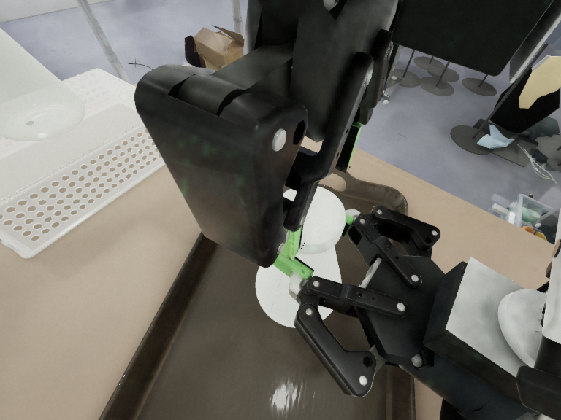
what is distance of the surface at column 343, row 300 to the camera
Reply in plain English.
Its depth is about 15.7cm.
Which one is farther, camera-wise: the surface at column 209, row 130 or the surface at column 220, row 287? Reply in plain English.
Probably the surface at column 220, row 287.
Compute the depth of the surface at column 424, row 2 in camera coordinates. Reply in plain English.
Depth: 4.8cm.
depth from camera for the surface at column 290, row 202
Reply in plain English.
Depth: 10.0cm.
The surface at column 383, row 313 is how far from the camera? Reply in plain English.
The camera is 15.3cm from the surface at column 383, row 313.
